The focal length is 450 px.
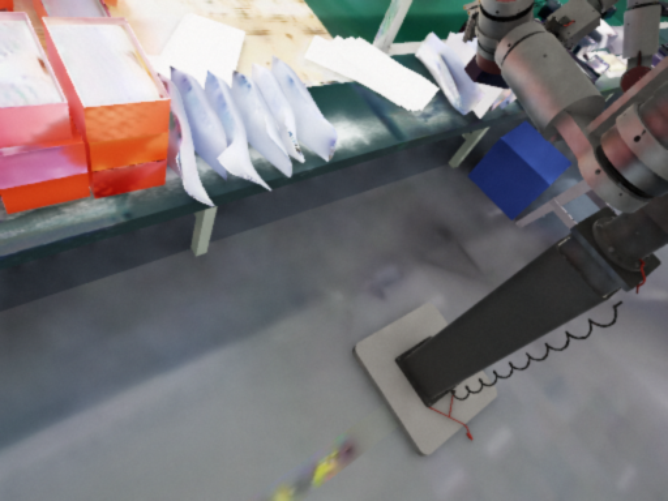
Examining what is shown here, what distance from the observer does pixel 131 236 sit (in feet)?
5.050

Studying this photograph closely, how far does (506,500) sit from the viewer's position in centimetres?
149.3

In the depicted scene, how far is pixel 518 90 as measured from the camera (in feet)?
2.057

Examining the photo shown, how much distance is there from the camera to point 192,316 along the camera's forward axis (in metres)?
1.462

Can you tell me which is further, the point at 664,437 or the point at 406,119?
the point at 664,437

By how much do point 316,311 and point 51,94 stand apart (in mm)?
1180

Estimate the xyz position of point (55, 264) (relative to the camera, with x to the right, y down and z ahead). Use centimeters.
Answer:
(-86.0, 4.2, 140.1)

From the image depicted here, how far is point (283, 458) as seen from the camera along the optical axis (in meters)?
1.325

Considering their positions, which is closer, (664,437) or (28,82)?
(28,82)

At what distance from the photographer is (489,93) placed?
1.202m

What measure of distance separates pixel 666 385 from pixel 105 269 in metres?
2.378

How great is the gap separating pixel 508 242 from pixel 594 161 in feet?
5.820

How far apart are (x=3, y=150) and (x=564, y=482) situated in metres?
1.863

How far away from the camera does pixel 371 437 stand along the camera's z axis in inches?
57.05

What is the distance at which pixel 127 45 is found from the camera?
2.158 ft

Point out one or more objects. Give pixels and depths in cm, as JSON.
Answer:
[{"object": "orange box", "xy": [101, 119], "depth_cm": 59.3}, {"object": "packed bag", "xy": [262, 133], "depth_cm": 83.4}]

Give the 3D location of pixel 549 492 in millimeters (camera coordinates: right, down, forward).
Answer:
(744, 833, 1563)

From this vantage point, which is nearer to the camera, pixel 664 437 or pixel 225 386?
pixel 225 386
